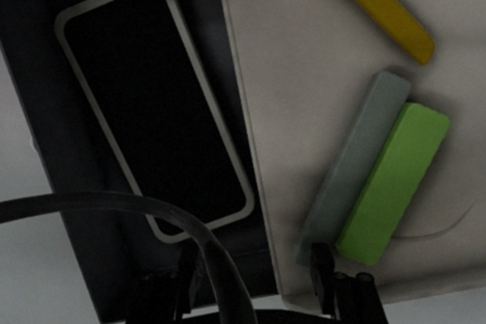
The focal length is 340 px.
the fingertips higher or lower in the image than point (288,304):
higher
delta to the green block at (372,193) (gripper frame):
right by 5.5 cm, up by 3.4 cm, forward by 0.6 cm
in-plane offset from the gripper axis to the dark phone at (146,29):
left by 6.7 cm, up by 11.2 cm
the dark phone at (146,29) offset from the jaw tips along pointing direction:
8.1 cm
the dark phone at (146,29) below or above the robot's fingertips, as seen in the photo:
above
